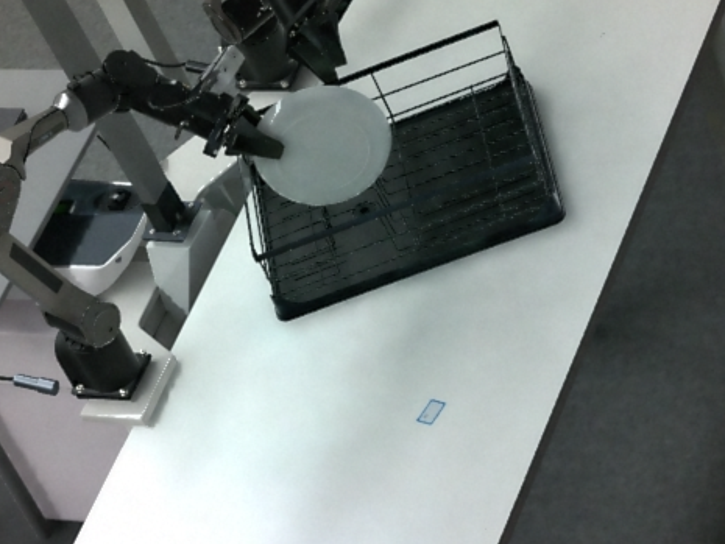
> depth of the black dish rack at <435, 192>
A rough figure will do. Write numbers in words.
four hundred twenty-six centimetres
> Tell me how far into the scene the pale grey plate at <320, 158> sits, measured from the camera. A rough figure will do. Write numbers in words.
four hundred twenty-four centimetres
> Measure the straight-line distance from the black dish rack at <435, 192> to the point at <119, 267>. A rough figure will do. Write numbers in words.
fifty-nine centimetres
> I need to know if the point at <384, 321> is closer than 600 centimetres to the camera.
yes
> Judging from the image, how far is the pale grey plate at <320, 158> from the point at <293, 532>? A rough figure will do. Write numbers in words.
fifty centimetres
> What distance separates the point at <423, 116> from the camera? A rough figure will do. Write numbers in words.
four hundred fifty-four centimetres
> The point at <293, 532> — depth? A rough figure will do. Write numbers in words.
four hundred ten centimetres
> How far does the point at <78, 74> lie from the point of view of this shot? A rough figure will do. Write numbers in words.
four hundred twenty-two centimetres
